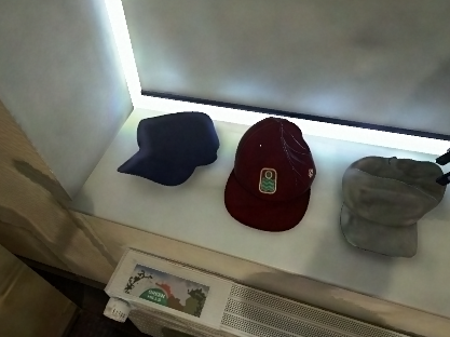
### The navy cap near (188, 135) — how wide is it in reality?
about 19.7 cm

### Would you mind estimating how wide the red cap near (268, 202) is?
about 17.9 cm

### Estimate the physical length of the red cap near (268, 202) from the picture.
about 26.1 cm

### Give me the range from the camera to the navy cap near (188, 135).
about 75.7 cm

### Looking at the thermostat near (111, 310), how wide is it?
about 5.8 cm

